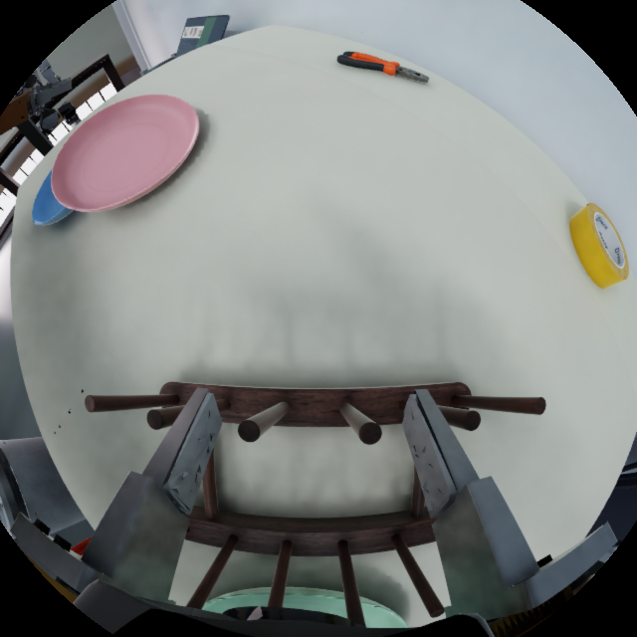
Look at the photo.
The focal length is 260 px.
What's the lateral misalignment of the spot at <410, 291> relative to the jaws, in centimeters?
7.3 cm to the right.
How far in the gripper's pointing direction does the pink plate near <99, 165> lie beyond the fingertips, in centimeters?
About 18.8 cm, forward only.
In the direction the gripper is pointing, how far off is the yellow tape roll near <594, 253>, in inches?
5.1 in in the pointing direction.
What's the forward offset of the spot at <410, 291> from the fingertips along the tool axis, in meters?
Around 0.119 m to go.
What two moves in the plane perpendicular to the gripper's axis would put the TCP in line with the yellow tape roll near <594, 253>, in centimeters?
It's 33.3 cm to the right and 6.1 cm up in the gripper's frame.
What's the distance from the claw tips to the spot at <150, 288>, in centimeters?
Roughly 18.6 cm.
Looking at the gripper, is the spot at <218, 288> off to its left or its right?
Left for the spot at <218, 288>.
